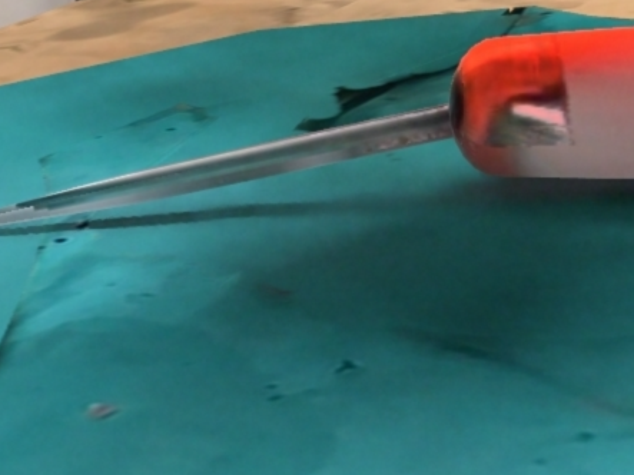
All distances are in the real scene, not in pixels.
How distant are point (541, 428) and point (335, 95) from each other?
0.15 meters

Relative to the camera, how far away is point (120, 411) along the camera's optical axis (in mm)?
214

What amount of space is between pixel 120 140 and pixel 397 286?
9.4cm

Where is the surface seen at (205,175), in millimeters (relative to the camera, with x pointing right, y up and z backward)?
(-18, 10, -275)

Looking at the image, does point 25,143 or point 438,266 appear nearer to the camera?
point 438,266

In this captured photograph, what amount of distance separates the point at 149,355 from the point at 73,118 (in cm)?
11.9

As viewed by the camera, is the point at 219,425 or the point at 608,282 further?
the point at 608,282

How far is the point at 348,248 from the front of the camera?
260 mm

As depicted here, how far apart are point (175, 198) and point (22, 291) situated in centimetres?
4.2

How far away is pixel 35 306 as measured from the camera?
249 millimetres

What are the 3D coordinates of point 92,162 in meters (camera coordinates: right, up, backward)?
(-0.041, 0.014, -0.311)

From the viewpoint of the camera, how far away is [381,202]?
278 millimetres

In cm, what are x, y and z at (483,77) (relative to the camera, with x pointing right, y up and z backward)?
(2.6, 2.5, -26.4)

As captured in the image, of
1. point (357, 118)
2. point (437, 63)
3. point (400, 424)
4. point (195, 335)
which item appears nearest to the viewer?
point (400, 424)

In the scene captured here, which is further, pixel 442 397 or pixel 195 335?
pixel 195 335

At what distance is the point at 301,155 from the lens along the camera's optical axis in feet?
0.90

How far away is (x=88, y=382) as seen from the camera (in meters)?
0.22

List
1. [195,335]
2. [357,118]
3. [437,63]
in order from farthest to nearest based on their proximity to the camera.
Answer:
[437,63] → [357,118] → [195,335]

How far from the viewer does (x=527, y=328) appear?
0.745 ft

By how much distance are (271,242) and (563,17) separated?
0.14 meters

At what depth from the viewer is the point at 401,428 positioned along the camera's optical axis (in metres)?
0.20

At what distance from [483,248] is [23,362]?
0.07 metres

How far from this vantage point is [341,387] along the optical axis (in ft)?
0.71
